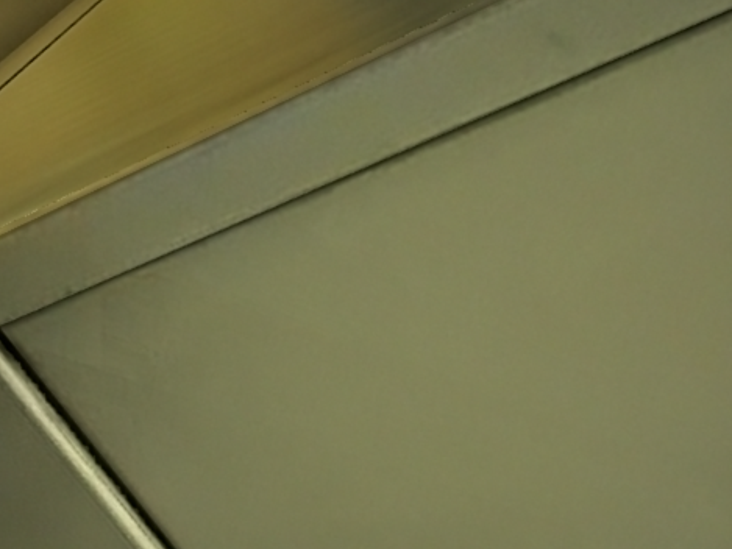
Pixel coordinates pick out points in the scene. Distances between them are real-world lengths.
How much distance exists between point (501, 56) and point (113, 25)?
23.9 centimetres

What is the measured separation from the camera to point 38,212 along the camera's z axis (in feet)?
0.754

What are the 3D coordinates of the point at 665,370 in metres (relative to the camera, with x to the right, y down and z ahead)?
(0.052, 0.017, 0.217)

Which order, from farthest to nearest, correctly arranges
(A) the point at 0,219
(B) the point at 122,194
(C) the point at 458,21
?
(A) the point at 0,219 > (B) the point at 122,194 > (C) the point at 458,21

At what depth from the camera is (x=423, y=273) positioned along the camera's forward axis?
0.713ft

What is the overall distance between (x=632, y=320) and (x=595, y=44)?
0.050 meters

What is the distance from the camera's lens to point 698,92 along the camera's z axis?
0.623 ft

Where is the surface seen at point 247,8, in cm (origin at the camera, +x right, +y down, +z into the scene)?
(-2.8, -6.2, 29.9)

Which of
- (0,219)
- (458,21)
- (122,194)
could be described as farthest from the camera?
(0,219)

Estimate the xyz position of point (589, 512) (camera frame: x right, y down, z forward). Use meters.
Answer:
(0.043, 0.046, 0.237)

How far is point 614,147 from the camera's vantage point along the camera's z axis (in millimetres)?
197

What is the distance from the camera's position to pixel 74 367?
0.805 feet

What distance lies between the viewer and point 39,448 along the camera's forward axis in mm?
255

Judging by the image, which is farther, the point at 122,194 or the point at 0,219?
the point at 0,219

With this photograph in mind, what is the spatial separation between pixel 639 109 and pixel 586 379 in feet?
0.172

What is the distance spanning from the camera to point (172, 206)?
21.8 centimetres

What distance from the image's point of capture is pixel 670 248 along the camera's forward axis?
0.670 feet

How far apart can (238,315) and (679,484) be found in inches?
3.44

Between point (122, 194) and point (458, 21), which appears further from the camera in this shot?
point (122, 194)

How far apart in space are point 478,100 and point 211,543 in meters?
0.118

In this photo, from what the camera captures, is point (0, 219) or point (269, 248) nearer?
point (269, 248)

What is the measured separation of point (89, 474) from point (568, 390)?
10.1 centimetres

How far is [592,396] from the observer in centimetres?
22.3
